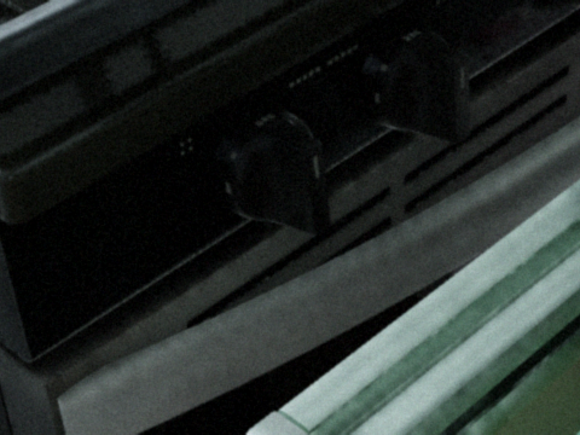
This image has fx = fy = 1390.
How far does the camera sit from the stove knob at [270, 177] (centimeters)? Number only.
61.8
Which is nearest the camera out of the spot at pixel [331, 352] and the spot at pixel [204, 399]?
spot at pixel [204, 399]
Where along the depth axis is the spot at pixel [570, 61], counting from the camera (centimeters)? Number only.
80.1
